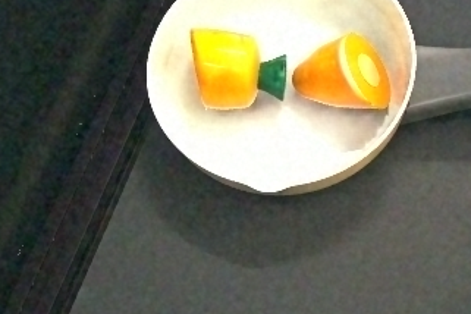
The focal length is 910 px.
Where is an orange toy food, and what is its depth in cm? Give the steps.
Pixel: (241, 75)
Edge pixels: (195, 68), (287, 68)
Size in the image = 287 - 195 = 92 px
Physical size ≈ 4.0 cm
Depth = focal length × physical size / size in the image = 910 × 4.0 / 92 = 39.6 cm
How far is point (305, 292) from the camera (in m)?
0.373
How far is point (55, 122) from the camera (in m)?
0.391
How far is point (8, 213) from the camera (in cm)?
37.1
